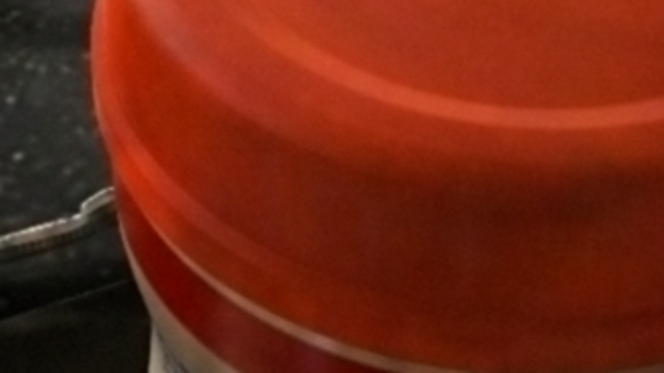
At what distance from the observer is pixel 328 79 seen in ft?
0.490

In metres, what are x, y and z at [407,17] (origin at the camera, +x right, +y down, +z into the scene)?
(0.006, -0.014, 0.156)

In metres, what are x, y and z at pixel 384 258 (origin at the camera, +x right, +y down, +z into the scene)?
(0.004, 0.006, 0.149)

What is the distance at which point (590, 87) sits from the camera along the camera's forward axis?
0.496ft

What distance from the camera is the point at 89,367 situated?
1.020 ft

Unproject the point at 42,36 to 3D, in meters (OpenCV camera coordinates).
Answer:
(-0.064, -0.033, 0.417)

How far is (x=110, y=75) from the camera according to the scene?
0.552 feet

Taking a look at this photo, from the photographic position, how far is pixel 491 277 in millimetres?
148

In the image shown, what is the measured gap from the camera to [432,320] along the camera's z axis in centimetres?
15.1

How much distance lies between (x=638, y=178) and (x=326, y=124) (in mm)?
24

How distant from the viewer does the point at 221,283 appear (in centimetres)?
16.0

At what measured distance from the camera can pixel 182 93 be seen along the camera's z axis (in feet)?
0.501

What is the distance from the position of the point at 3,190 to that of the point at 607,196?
10.02 inches

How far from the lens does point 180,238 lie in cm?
16.1

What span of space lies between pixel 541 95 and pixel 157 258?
0.133 feet
